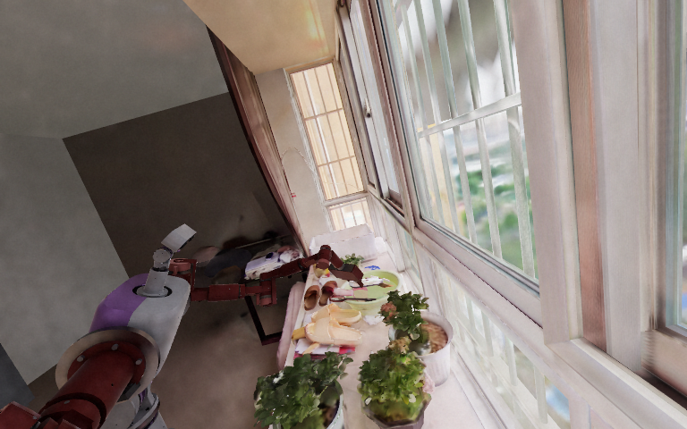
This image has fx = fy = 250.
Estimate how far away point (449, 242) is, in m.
0.639
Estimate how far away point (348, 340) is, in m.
1.118
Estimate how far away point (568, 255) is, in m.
0.258
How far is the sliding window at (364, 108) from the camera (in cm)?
139.2
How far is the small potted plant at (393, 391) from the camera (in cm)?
74.7
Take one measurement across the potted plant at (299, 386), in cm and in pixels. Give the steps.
Real span ≈ 25.8 cm
Edges: (255, 386), (341, 386)
Span in pixels = 341 − 255 = 86 px
